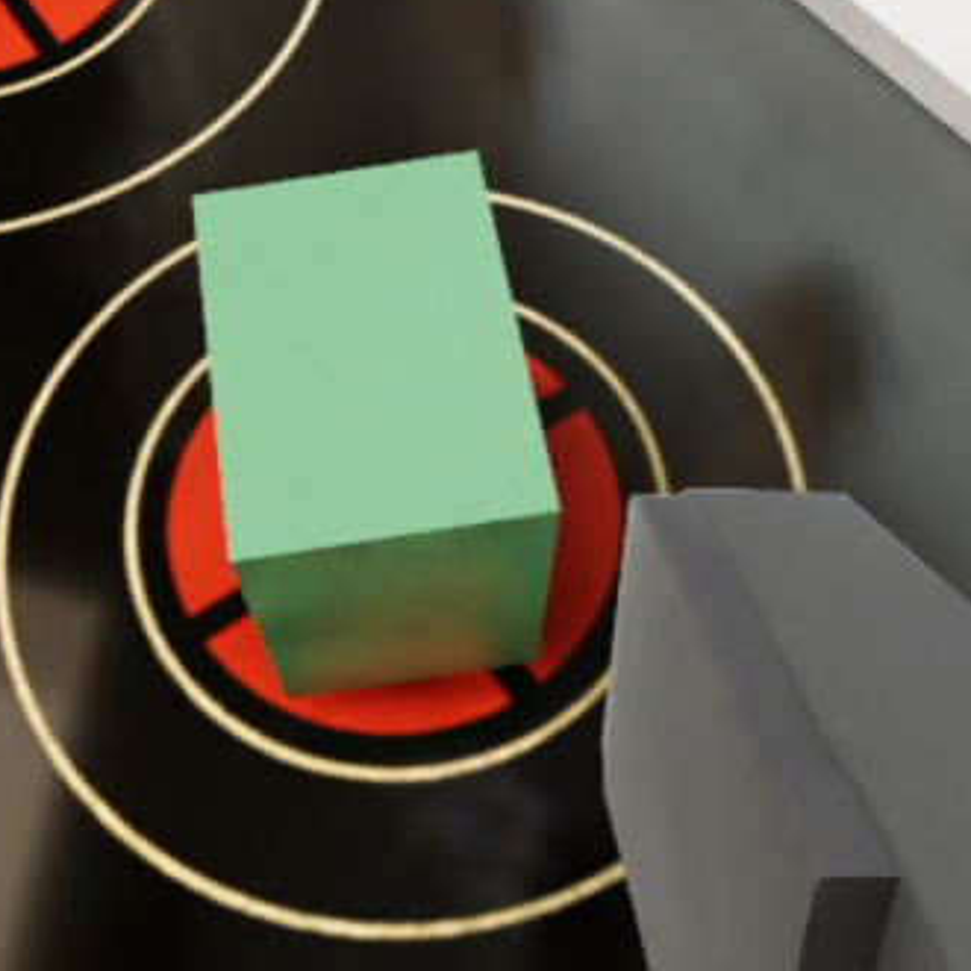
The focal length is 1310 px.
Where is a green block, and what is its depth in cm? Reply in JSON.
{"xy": [395, 510], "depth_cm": 10.5}
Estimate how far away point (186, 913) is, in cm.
13.0
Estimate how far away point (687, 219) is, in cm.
16.2
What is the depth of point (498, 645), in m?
0.132
